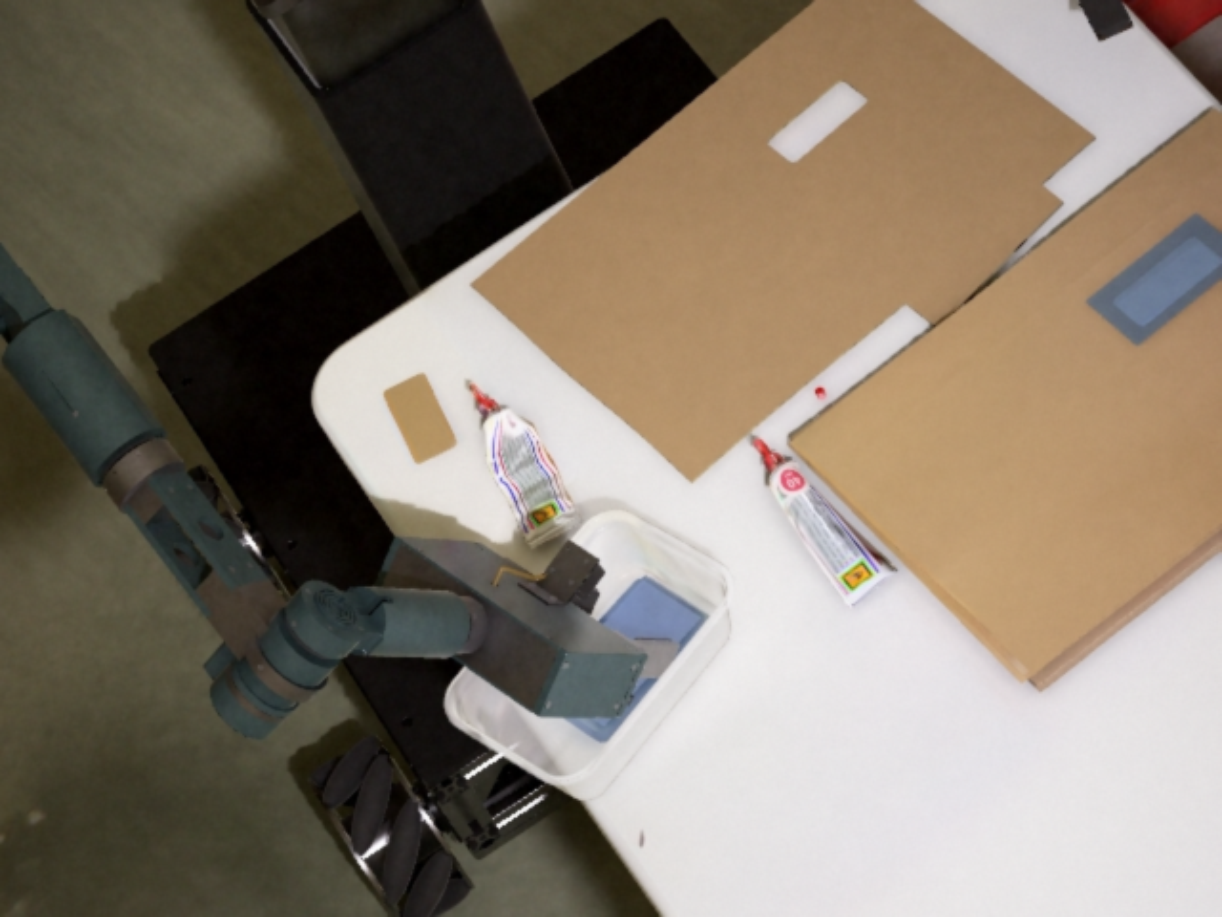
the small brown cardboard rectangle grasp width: 0.1 feet
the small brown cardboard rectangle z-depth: 8.8 feet
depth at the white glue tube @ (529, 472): 8.6 feet
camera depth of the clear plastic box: 8.3 feet
